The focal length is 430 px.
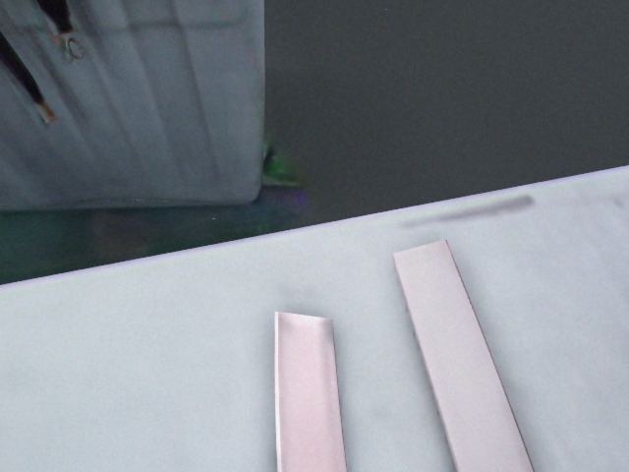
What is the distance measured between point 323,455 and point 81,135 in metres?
0.854

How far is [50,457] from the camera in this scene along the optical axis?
0.111 m

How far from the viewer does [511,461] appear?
0.357 feet

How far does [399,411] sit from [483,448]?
2.3 cm

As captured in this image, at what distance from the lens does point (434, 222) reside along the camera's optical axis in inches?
6.10

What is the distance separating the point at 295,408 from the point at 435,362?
0.043 m

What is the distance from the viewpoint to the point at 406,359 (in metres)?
0.129

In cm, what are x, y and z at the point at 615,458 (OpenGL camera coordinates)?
(8.3, -6.1, -11.8)

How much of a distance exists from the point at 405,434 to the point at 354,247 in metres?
0.060

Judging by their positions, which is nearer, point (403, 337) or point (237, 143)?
point (403, 337)

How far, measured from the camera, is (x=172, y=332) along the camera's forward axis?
129 mm

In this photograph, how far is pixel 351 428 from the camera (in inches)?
4.64

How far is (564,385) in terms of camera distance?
127 mm

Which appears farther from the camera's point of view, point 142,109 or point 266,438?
point 142,109

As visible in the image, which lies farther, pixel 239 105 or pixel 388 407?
pixel 239 105

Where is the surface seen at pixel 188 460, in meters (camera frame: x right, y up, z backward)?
(-0.033, -0.059, -0.112)

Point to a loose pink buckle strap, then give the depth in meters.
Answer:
(302, 404), 0.113 meters

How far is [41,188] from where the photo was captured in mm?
948
